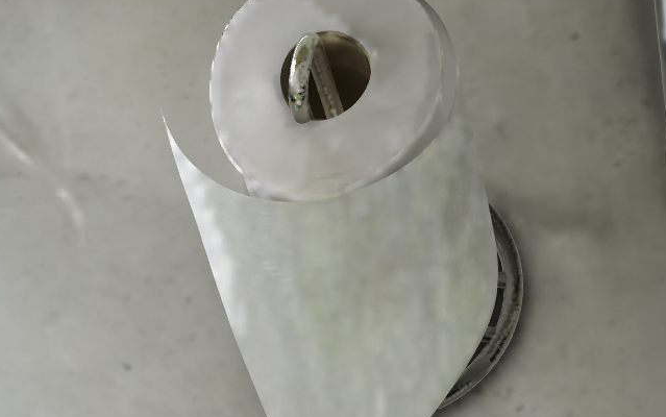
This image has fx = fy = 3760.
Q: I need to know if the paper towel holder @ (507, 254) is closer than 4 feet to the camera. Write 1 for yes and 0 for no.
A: 0
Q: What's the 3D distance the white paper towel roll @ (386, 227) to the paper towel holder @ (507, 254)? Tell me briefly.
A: It comes to 0.8 feet.
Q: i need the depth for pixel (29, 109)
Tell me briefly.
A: That's 6.6 feet.
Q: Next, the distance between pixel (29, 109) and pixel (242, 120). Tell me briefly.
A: Around 1.2 feet, point to point.
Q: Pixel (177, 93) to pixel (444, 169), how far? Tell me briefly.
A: They're about 1.1 feet apart.
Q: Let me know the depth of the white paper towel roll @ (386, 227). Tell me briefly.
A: Roughly 5.6 feet from the viewpoint.
